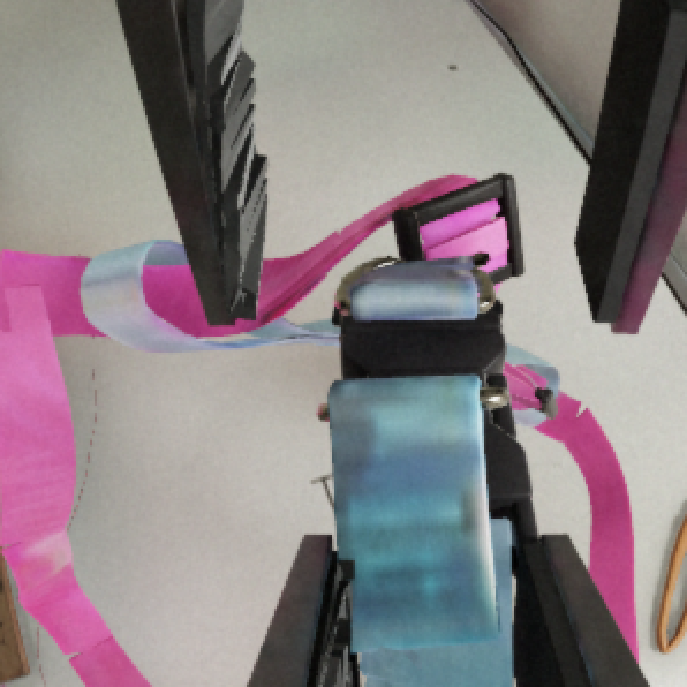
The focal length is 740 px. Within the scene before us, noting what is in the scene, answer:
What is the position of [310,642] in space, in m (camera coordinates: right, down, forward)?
(-0.004, 0.030, 0.071)

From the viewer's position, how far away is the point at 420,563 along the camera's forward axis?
85 millimetres

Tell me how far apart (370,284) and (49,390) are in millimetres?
82

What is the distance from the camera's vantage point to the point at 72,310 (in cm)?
16.2

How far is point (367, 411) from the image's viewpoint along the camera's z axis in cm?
9.1

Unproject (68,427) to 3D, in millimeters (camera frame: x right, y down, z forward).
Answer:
(-62, 17, 157)

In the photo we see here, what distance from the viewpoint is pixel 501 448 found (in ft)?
0.336

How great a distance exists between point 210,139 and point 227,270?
2.0 cm

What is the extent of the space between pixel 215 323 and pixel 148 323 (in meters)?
0.050

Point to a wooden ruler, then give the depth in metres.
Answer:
[3,648], 0.327 metres

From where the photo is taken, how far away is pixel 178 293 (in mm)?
166

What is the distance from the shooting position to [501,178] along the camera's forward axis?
0.458ft

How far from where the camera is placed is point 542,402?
0.716ft

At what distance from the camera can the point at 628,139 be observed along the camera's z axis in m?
0.084

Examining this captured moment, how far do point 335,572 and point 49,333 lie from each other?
0.322 ft
